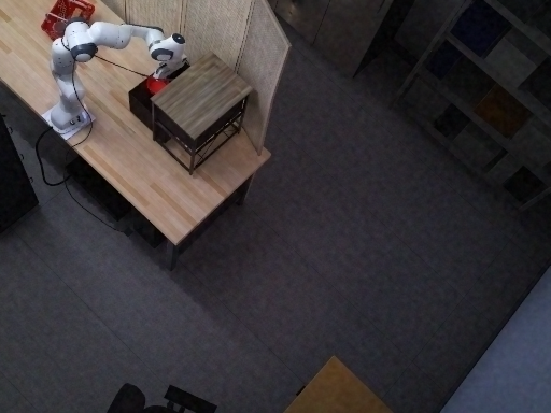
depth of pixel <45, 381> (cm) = 379
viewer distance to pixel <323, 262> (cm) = 436
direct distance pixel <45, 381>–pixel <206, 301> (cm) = 105
